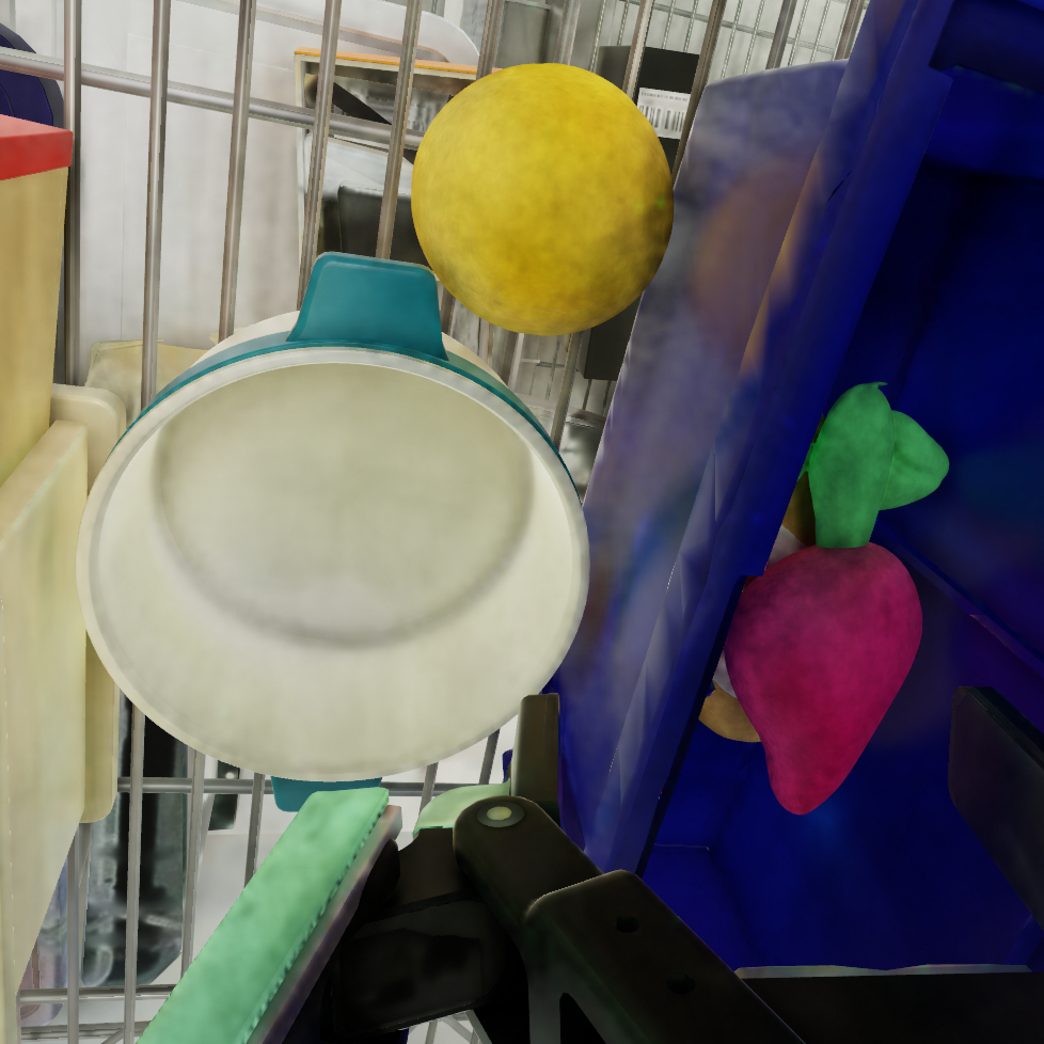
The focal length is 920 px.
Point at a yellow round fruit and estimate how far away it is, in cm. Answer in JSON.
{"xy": [568, 193], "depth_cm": 20.2}
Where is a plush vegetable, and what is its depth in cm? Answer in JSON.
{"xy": [843, 635], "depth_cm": 23.6}
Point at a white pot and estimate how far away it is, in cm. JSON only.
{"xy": [321, 475], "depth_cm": 27.9}
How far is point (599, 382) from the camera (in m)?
1.08
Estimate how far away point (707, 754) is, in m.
0.35
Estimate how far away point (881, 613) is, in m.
0.24
